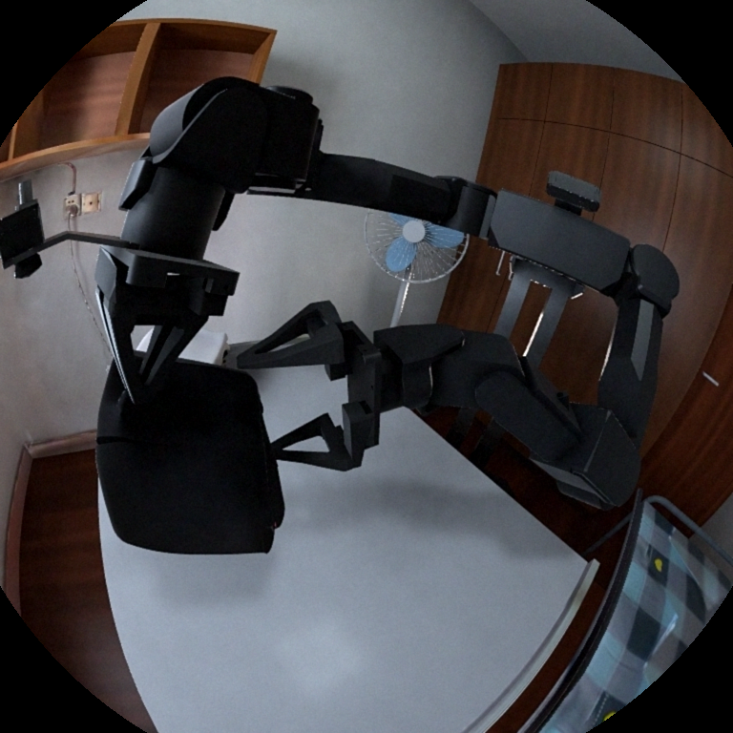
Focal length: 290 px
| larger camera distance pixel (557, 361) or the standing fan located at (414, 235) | pixel (557, 361) |
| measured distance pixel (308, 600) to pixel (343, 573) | 5.6 centimeters |
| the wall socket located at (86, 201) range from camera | 56.2 centimeters |
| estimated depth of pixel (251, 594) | 24.1 centimeters |
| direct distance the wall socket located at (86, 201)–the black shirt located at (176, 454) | 111.2 centimeters |
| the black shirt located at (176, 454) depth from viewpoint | 16.6 centimeters |
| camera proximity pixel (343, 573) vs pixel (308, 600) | pixel (308, 600) |
